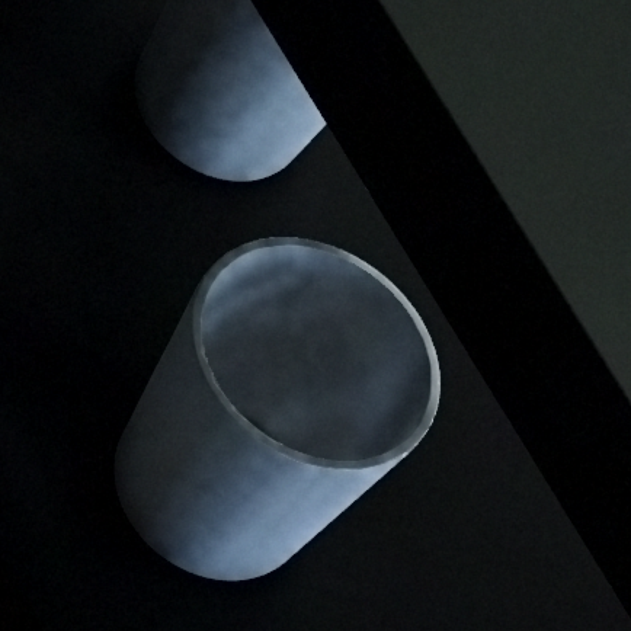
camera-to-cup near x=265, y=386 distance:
1.53 metres
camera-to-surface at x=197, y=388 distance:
1.44 metres
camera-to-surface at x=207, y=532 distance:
1.48 metres
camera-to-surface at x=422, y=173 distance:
1.24 metres
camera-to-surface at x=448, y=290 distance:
1.25 metres
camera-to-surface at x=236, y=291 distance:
1.49 metres
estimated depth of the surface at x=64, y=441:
1.52 metres
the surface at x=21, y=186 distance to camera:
1.57 metres
